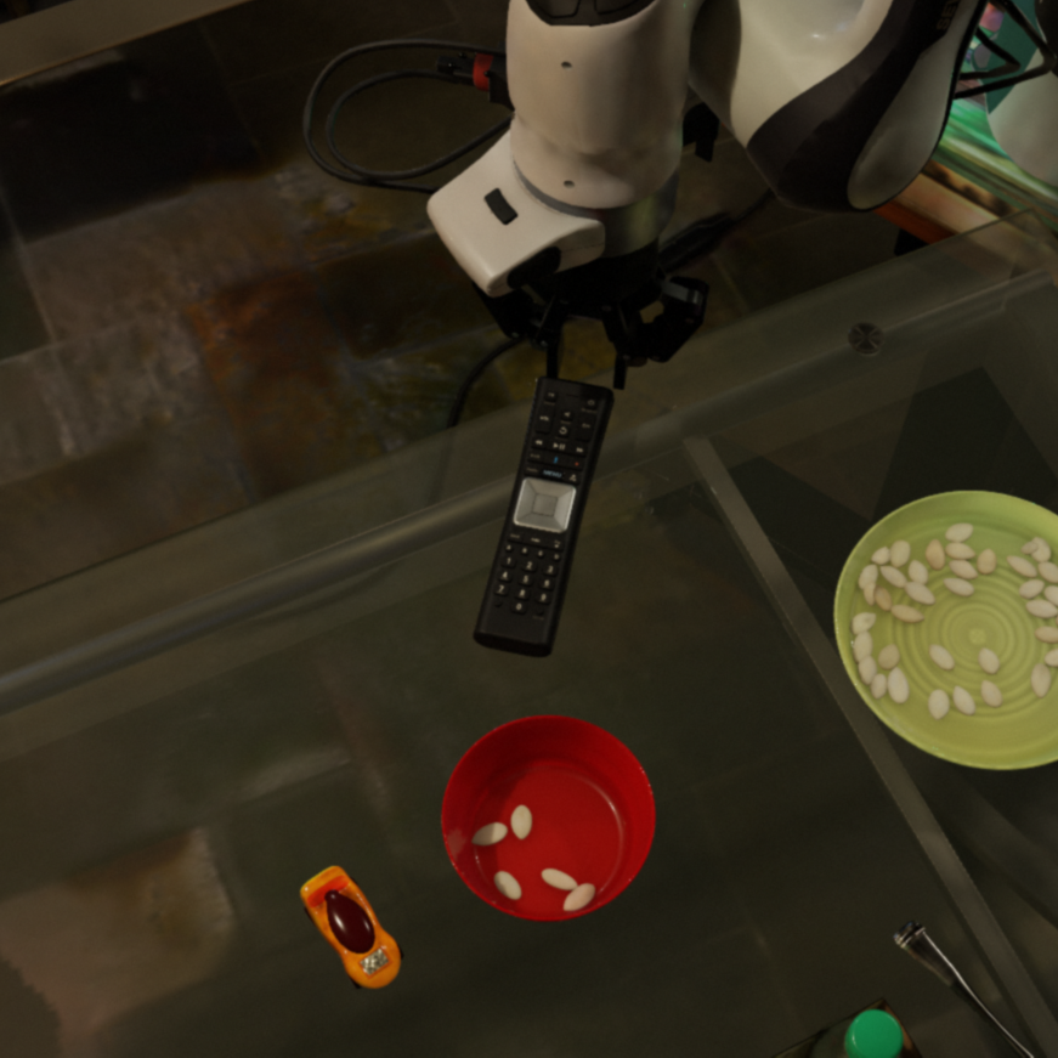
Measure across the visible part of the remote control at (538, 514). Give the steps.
Real size ≈ 4.7 cm
Edges: (507, 507), (580, 525)
Size in the image = √((580 − 507)² + (525 − 507)²) = 75 px
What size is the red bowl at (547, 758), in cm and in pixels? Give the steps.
Real size ≈ 11.7 cm
Edges: (473, 892), (622, 743)
Size in the image = √((622 − 473)² + (892 − 743)²) = 211 px
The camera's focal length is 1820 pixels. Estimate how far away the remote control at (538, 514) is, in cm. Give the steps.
Distance = focal length × real size ÷ size in the image = 1820 × 4.7 ÷ 75 = 114.1 cm
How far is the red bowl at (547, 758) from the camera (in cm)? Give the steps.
Distance = focal length × real size ÷ size in the image = 1820 × 11.7 ÷ 211 = 100.9 cm
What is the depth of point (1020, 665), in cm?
111.6
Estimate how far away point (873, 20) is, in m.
0.826
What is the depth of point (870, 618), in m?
1.125
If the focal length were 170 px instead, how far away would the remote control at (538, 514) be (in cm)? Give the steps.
Distance = focal length × real size ÷ size in the image = 170 × 4.7 ÷ 75 = 10.7 cm
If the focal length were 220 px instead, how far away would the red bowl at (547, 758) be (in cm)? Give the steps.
Distance = focal length × real size ÷ size in the image = 220 × 11.7 ÷ 211 = 12.2 cm
